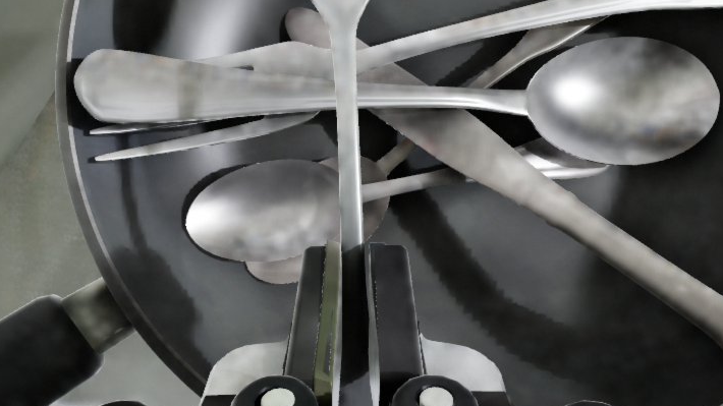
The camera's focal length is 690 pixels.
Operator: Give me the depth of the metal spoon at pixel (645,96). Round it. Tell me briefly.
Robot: Roughly 0.21 m.
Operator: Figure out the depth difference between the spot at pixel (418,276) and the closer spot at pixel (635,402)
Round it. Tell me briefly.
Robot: 0.03 m, approximately.
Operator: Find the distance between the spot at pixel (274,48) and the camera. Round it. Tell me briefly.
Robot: Roughly 0.19 m from the viewpoint.
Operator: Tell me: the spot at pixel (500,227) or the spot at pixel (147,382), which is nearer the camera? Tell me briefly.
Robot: The spot at pixel (500,227), I think.
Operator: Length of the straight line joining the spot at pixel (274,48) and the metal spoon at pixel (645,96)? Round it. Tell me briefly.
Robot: Roughly 0.11 m in a straight line.
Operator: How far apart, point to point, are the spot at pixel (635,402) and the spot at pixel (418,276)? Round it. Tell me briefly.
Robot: Roughly 0.07 m.
